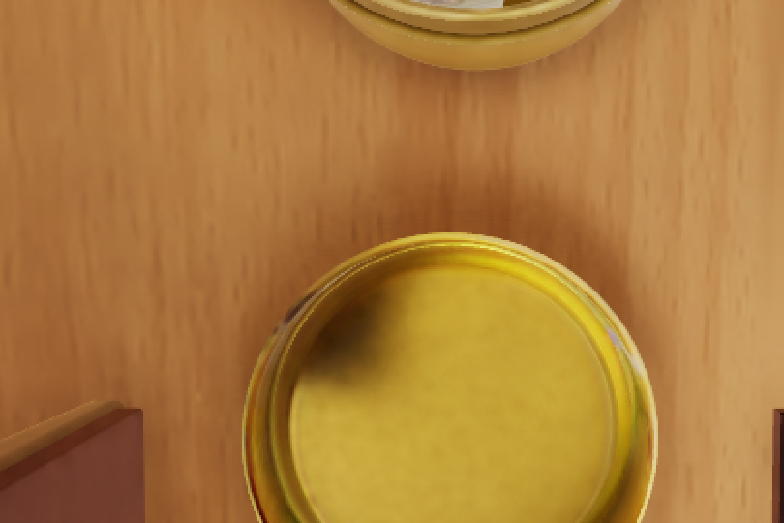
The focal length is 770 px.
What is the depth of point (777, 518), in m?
0.097
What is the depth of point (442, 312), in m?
0.129
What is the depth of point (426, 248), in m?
0.129
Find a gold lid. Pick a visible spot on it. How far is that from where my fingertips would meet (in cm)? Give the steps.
Where the fingertips would meet: at (461, 446), depth ≈ 11.4 cm
Gold lid: at (428, 485), depth ≈ 13.0 cm
Ahead = object depth - fingertip depth = 13.0 - 11.4 = 1.6 cm
Right of the fingertips ≈ -0.6 cm
Down from the fingertips ≈ 1.1 cm
Straight-line distance = sqrt(ahead^2 + right^2 + down^2) = sqrt(1.6^2 + (-0.6)^2 + 1.1^2) = 2.0 cm
